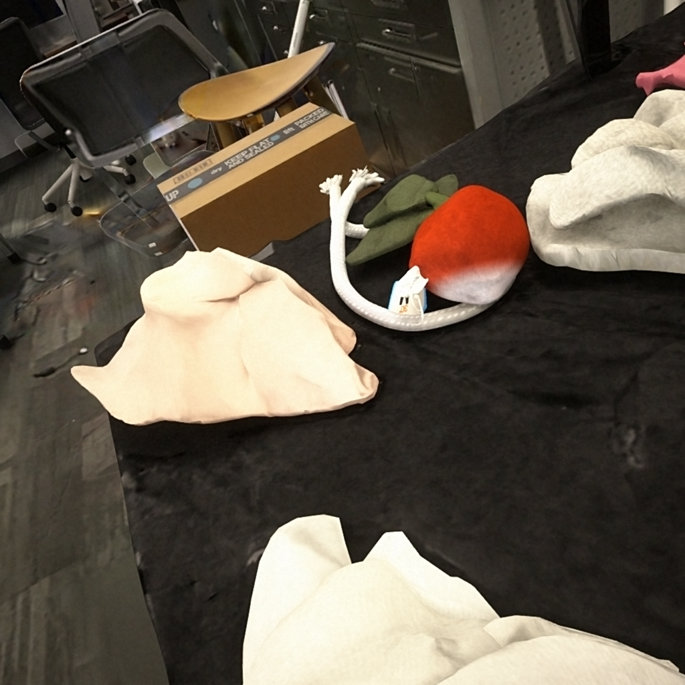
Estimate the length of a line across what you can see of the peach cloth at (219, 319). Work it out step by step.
Actual size ≈ 11.8 cm
Endpoints: (213, 250), (228, 420)
Size in pixels = √((228 − 213)² + (420 − 250)²) = 171 px
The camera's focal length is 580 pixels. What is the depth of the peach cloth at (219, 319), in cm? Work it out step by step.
Depth = focal length × actual size ÷ size in pixels = 580 × 11.8 ÷ 171 = 40.0 cm
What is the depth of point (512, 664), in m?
0.20
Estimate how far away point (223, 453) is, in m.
0.42
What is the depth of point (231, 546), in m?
0.36
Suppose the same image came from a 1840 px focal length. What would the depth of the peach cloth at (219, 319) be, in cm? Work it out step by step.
Depth = focal length × actual size ÷ size in pixels = 1840 × 11.8 ÷ 171 = 127.0 cm
